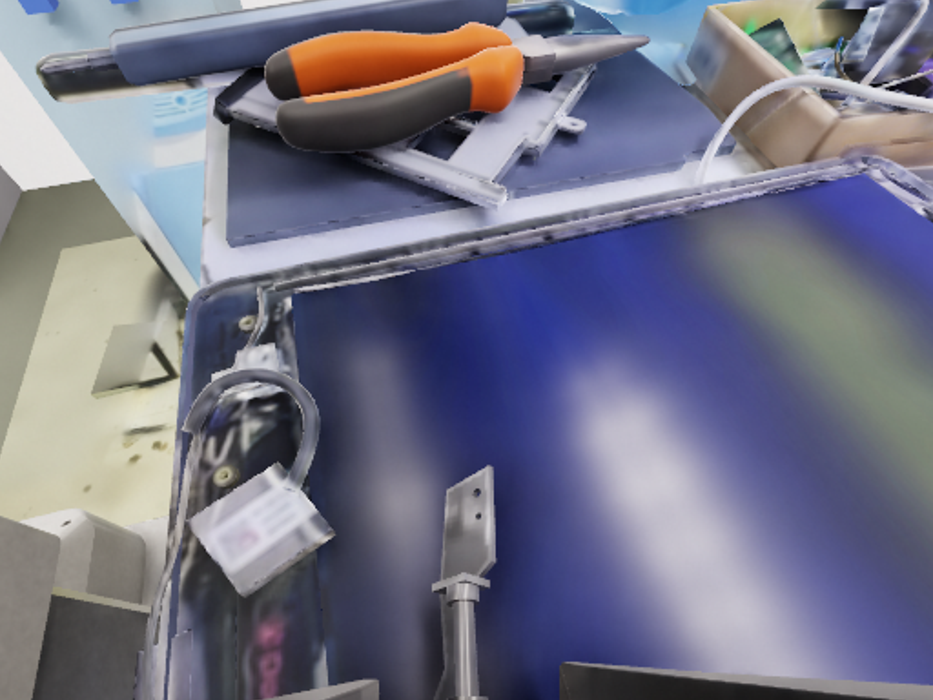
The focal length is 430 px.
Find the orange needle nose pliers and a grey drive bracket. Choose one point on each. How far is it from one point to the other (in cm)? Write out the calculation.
Orange needle nose pliers: at (314, 102), depth: about 15.4 cm
Grey drive bracket: at (476, 164), depth: about 16.9 cm
Gap across the image: about 6.0 cm
Depth gap = 16.9 - 15.4 = 1.5 cm
Straight-line distance = sqrt(gap across the image^2 + depth gap^2) = sqrt(6.0^2 + 1.5^2) = 6.2 cm
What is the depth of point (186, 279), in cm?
102.6
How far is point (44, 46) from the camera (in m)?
0.65
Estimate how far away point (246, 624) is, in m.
0.09
